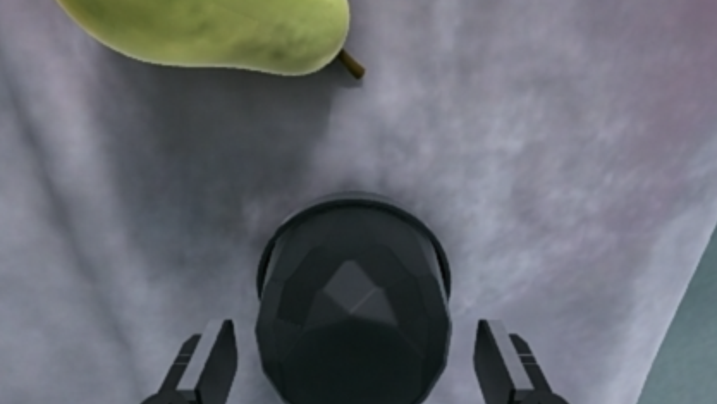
Q1. Give me the range from the camera to point <245, 238>. Write numbers in words.
A1. twenty-one centimetres

Q2. Depth to point <114, 380>, please. Write numbers in words.
A2. twenty-three centimetres

Q3. Please tell me the depth of the black dice cup seen at <380, 277> as seen from the camera. Write numbers in words.
A3. fifteen centimetres

Q4. What's the camera's distance to point <697, 214>? Write numbers in words.
A4. twenty centimetres

Q5. For this image, determine the depth of point <401, 83>. Write numbers in words.
A5. nineteen centimetres

Q6. Which of point <305, 396> and point <155, 152> is at the front, depth-wise?
A6. point <305, 396>

Q7. Estimate depth: point <600, 255>. Write numbers in words.
A7. twenty-one centimetres

